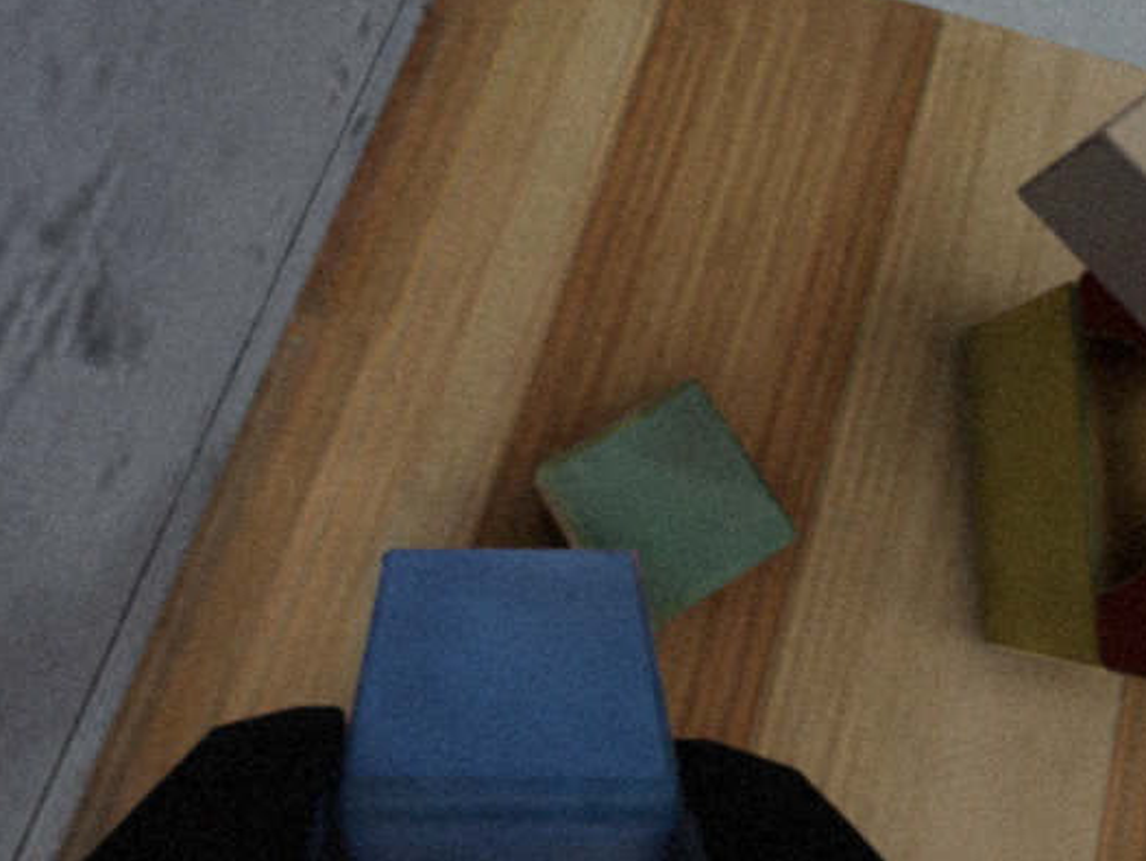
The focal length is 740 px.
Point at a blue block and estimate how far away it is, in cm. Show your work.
Location: (545, 790)
Opposite edges: (342, 753), (674, 753)
Size in the image = 674 - 342 = 332 px
Real size ≈ 2.9 cm
Distance from the camera = focal length × real size / size in the image = 740 × 2.9 / 332 = 6.5 cm
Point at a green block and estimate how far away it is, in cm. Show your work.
Location: (656, 469)
Opposite edges: (611, 422), (716, 589)
Size in the image = √((716 - 611)² + (589 - 422)²) = 197 px
Real size ≈ 2.9 cm
Distance from the camera = focal length × real size / size in the image = 740 × 2.9 / 197 = 10.9 cm
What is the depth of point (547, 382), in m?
0.15
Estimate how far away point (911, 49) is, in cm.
16.2
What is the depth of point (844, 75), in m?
0.16
